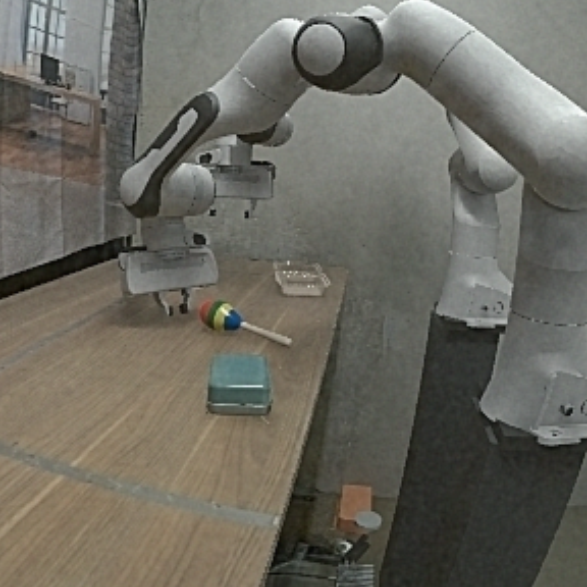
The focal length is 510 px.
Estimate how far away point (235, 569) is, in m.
0.351
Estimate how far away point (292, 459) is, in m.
0.521
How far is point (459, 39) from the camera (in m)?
0.535
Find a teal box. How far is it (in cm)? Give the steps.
Location: (249, 386)
Opposite edges: (208, 380), (270, 380)
Apparent size = 270 - 208 = 62 px
True size ≈ 7.8 cm
Depth = focal length * true size / apparent size = 510 * 7.8 / 62 = 64.2 cm
